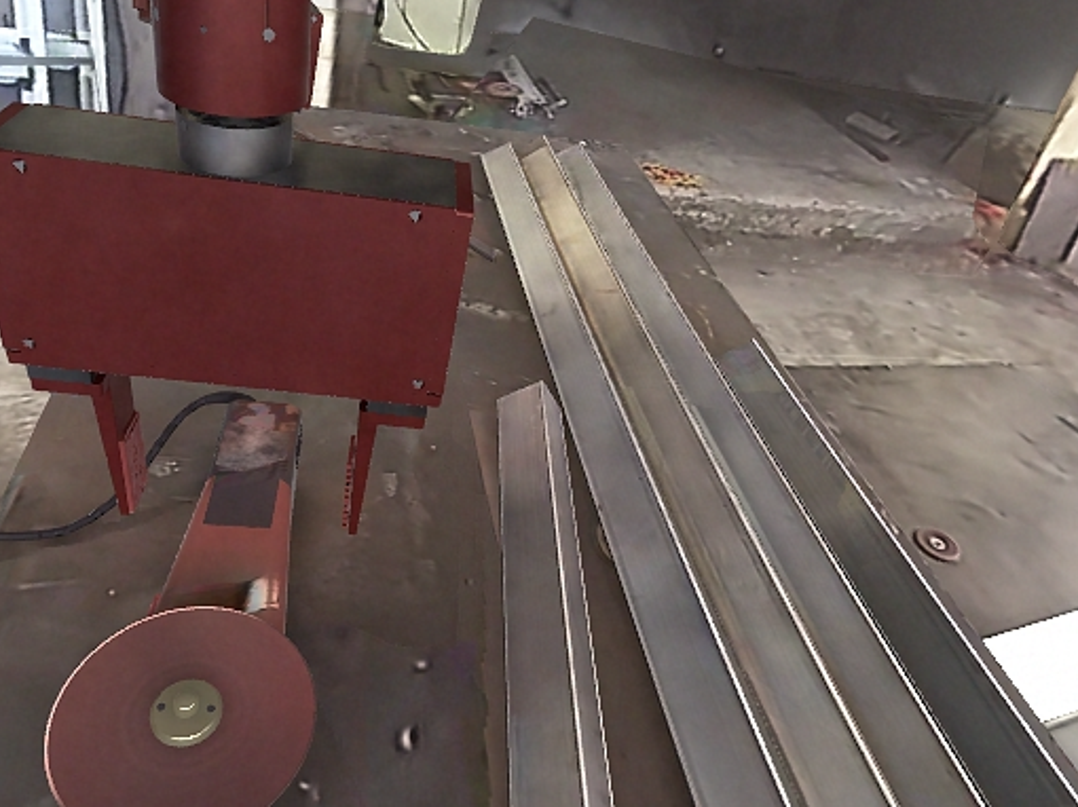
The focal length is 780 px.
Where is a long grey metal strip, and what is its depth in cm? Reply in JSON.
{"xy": [565, 776], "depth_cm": 38.7}
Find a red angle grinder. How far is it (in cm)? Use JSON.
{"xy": [184, 723], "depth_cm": 32.1}
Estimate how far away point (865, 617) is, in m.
0.49
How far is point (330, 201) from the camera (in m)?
0.25
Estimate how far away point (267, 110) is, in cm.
23.6
